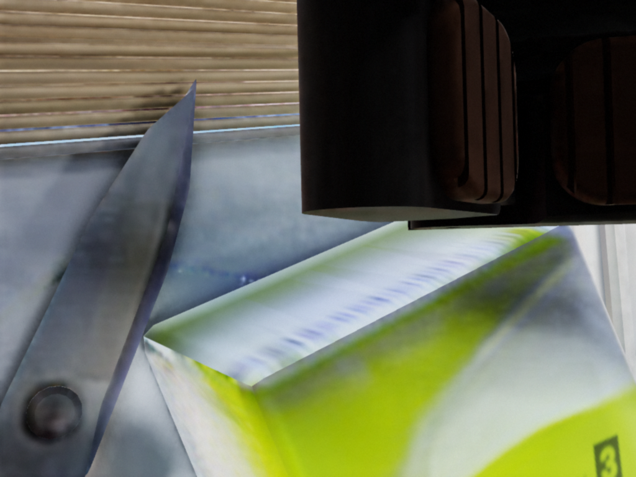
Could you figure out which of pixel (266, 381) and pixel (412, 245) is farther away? Pixel (412, 245)
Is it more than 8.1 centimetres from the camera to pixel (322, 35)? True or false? False
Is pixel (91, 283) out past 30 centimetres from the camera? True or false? False
